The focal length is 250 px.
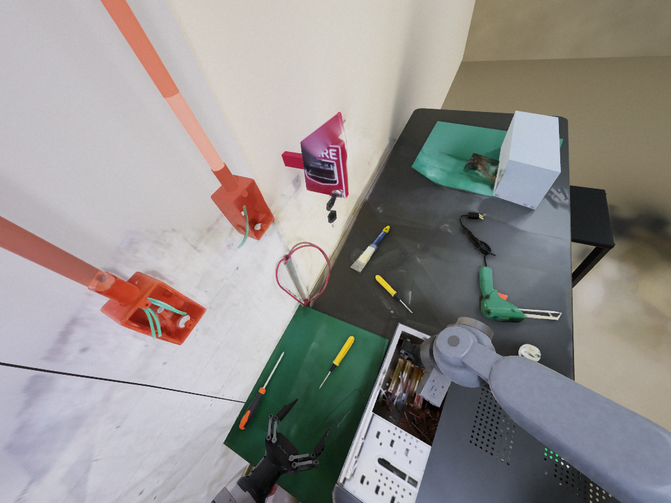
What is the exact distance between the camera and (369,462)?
1.544 ft

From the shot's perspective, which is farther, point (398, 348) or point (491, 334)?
point (398, 348)

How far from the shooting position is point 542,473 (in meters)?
0.42

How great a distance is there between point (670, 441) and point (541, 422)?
0.293 feet

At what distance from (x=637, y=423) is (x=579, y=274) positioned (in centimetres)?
161.2

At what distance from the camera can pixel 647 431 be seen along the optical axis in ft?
0.74

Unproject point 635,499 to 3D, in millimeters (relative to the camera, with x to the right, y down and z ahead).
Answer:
(261, 216, 215)

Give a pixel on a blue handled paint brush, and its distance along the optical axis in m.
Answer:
(369, 249), 0.947 m

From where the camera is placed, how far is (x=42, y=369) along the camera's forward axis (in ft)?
0.95

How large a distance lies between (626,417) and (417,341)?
44.2cm

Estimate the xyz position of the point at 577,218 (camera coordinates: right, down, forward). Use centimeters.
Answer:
(130.9, -17.9, 133.4)

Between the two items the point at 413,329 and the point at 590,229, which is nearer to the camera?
the point at 413,329

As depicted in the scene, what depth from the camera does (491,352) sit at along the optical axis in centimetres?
35.4

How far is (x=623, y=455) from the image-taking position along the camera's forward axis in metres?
0.23

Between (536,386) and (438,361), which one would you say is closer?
(536,386)

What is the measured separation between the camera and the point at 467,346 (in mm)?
377

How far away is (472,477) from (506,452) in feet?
0.25

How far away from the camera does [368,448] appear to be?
0.48m
